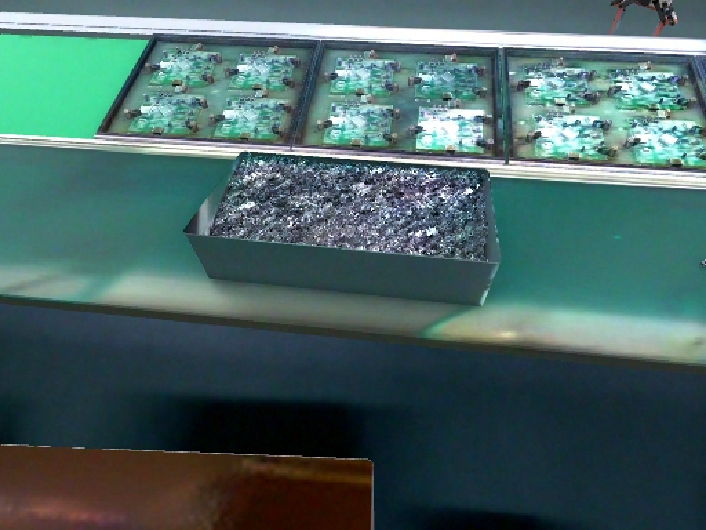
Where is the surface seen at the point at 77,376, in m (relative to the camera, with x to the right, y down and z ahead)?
(-0.747, 0.301, 1.395)

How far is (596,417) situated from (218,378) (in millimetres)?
974

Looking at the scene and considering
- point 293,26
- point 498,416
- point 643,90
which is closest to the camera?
point 643,90

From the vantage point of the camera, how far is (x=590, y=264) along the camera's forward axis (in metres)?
0.648

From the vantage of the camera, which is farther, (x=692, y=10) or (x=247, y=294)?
(x=692, y=10)

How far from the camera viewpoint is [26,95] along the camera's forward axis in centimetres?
89.4

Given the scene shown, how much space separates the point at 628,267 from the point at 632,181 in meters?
0.150

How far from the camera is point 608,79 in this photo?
0.851m

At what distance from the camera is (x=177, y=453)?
638 millimetres

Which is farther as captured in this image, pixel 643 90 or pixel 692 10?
pixel 692 10

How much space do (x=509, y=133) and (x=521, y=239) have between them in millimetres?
193

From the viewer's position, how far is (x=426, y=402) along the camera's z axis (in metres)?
1.320

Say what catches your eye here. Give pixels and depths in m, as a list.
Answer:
- circuit board tray (564, 87): 0.842 m
- silver conveyor rails (202, 26): 0.967 m

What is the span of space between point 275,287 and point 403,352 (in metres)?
0.815

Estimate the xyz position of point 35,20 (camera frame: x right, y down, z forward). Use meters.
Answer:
(-0.619, -0.477, 1.001)

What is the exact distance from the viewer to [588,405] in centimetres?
130.0

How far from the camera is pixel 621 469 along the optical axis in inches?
47.74

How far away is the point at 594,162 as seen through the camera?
749 millimetres
